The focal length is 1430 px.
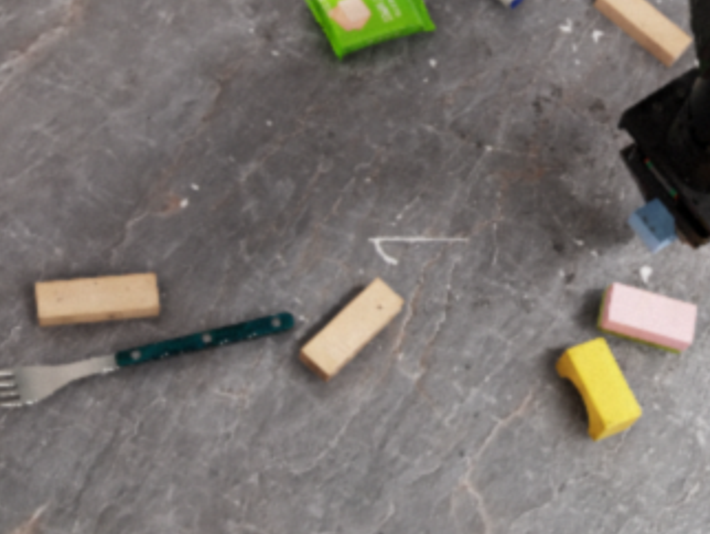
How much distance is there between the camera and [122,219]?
3.139 ft

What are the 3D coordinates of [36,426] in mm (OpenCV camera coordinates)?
(-196, 98, 887)

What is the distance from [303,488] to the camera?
2.938 feet

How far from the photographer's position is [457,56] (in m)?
1.057

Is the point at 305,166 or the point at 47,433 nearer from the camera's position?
the point at 47,433

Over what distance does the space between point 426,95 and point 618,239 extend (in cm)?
17.2

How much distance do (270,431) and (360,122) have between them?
241 mm

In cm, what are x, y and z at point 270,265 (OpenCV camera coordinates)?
(-5.6, -0.1, 95.9)

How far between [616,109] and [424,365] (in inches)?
10.27

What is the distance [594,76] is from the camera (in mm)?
1069

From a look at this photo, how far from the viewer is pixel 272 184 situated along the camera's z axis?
38.81 inches

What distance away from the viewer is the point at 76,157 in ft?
3.185

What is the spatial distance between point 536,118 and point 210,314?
287 mm

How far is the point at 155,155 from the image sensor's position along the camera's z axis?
0.981 meters

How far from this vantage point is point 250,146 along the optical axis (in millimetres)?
996

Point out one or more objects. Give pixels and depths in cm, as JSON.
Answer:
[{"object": "natural wood block", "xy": [649, 25], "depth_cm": 108.0}, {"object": "fork", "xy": [47, 380], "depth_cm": 89.7}, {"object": "yellow wood block", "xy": [605, 420], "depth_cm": 91.5}, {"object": "pink wood block", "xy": [653, 316], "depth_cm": 95.3}]
